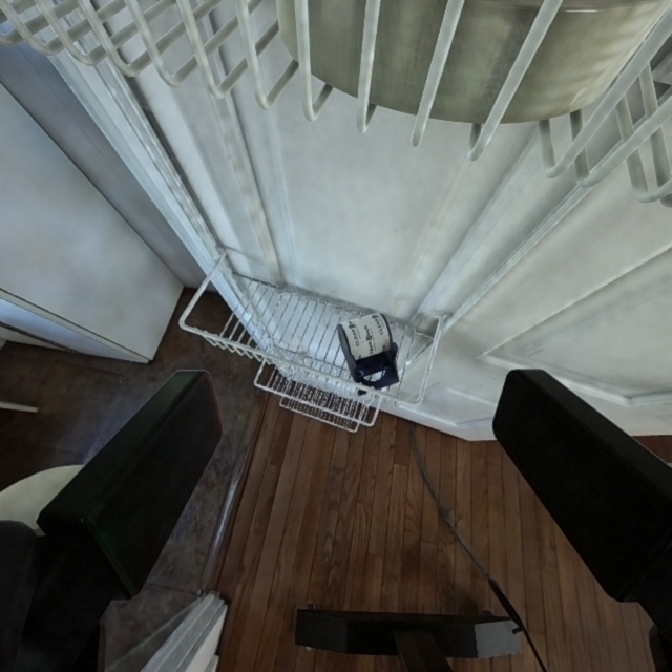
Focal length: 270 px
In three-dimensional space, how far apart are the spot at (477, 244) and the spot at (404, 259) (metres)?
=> 0.068
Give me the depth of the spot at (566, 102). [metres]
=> 0.064
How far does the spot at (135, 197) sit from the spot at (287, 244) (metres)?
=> 0.775
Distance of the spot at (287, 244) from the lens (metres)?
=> 0.324
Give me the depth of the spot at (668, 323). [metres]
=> 0.238
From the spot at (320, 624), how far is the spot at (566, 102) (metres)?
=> 1.071
